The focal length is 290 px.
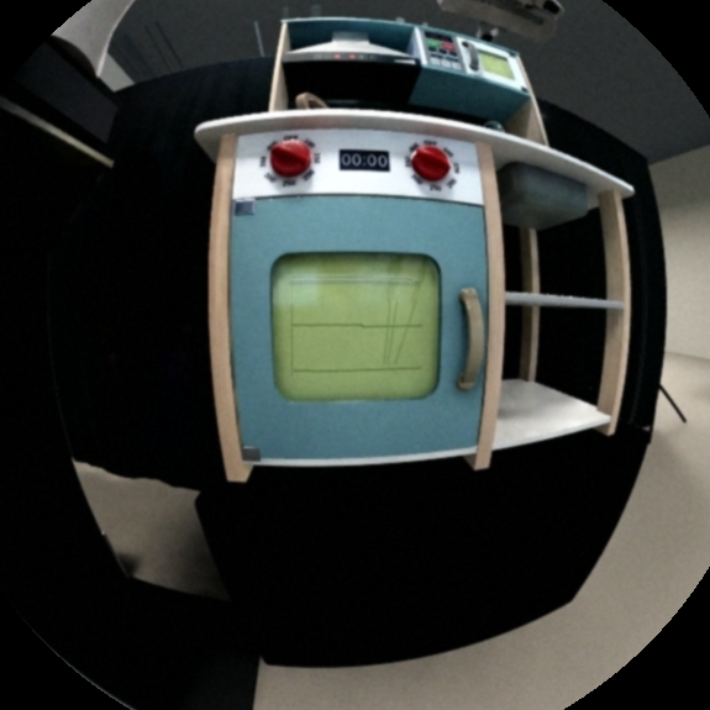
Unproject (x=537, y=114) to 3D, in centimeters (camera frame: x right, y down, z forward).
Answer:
(36.0, -45.7, 35.2)

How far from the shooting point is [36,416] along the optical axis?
0.15 meters

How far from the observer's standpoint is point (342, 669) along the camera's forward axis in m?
0.31

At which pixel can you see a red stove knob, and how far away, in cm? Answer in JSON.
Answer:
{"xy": [436, 161], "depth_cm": 22.6}

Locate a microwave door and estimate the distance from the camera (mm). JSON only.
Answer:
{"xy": [504, 66], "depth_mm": 337}

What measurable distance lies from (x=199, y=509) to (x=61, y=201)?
33.4cm

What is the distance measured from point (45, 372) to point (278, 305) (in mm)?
248

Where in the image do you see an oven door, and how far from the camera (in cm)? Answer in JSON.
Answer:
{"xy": [404, 347], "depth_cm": 27.7}

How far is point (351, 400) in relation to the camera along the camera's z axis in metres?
0.28

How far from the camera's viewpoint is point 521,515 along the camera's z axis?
271mm

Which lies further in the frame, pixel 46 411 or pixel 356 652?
pixel 356 652

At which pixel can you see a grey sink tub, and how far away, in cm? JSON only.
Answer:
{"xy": [524, 185], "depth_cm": 27.3}

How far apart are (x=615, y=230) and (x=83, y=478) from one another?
1.65 metres

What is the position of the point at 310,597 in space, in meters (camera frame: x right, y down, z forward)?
(-0.050, 0.288, 0.264)

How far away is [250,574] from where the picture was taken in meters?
0.25

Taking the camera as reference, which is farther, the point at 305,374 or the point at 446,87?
the point at 446,87

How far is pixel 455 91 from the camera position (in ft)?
1.27

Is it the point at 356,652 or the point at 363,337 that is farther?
the point at 356,652

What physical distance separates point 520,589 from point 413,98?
2.959 feet

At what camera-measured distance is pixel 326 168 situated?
0.23m

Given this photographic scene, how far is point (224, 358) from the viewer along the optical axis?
10.03 inches
